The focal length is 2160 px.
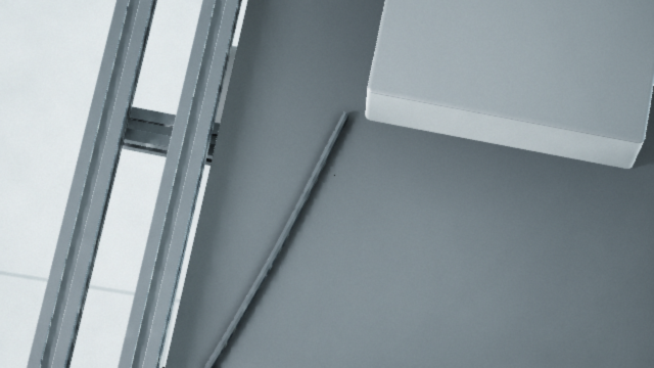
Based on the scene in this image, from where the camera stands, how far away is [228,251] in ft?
5.902

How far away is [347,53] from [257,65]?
0.258ft

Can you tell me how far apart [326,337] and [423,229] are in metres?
0.124

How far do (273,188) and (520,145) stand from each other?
0.211 meters

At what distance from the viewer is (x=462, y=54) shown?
1780mm

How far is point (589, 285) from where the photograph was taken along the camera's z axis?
1.793 metres

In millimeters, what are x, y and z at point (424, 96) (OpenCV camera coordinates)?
(80, -71, 1769)

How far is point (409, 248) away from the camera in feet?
5.910

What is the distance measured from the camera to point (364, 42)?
185.7 centimetres

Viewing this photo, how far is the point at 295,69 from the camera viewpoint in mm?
1849

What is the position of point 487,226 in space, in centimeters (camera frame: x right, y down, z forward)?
(13.5, 3.5, 180.8)

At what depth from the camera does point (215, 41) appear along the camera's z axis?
6.022ft

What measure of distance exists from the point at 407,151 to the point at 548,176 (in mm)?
121

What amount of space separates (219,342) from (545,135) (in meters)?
0.318

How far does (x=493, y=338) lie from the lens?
1.779 meters

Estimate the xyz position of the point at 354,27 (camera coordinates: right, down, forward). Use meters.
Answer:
(0.023, -0.135, 1.861)

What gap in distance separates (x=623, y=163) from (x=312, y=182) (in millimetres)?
262

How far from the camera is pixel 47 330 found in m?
1.753
